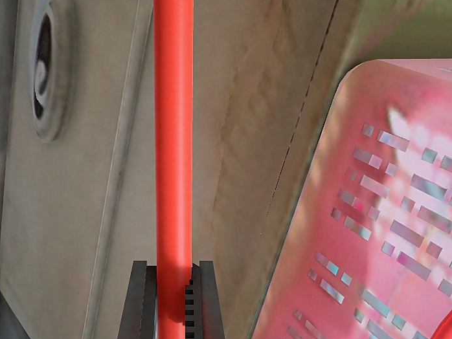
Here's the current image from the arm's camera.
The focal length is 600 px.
**Question:** How close are the fingertips to the brown cabinet drawer at pixel (65,129), distance-wise? Round it.
**Answer:** The brown cabinet drawer at pixel (65,129) is 33 centimeters away.

